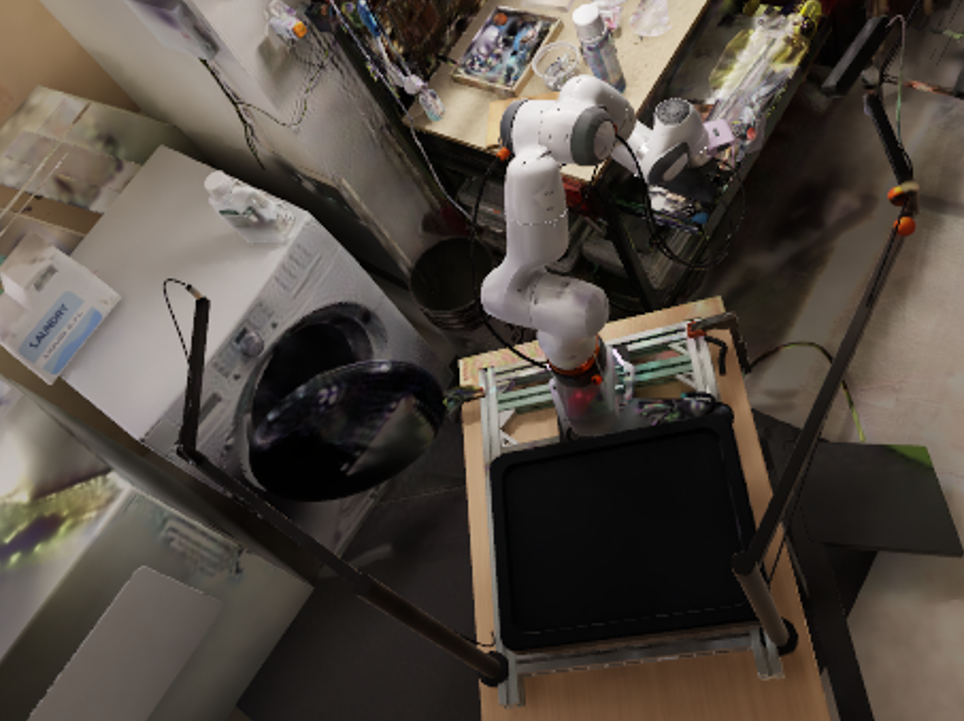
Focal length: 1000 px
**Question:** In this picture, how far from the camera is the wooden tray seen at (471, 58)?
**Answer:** 2.64m

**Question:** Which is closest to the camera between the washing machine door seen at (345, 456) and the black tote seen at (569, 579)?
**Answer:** The black tote

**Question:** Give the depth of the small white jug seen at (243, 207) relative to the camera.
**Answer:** 2.40m

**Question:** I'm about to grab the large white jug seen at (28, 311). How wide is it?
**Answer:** 0.23m

